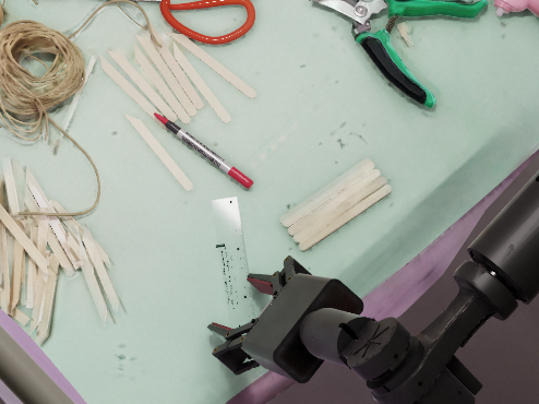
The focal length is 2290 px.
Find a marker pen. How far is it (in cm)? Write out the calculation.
Position in the image: (219, 163)
Opposite edges: (153, 112), (230, 169)
Size in the image = √((230 - 153)² + (169 - 112)²) = 96 px
Physical size ≈ 10.0 cm
Depth = focal length × physical size / size in the image = 2290 × 10.0 / 96 = 238.5 cm
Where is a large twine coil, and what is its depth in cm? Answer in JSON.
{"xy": [25, 91], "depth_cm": 235.5}
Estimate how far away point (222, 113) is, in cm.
236.8
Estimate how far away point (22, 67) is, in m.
2.33
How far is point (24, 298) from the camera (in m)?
2.33
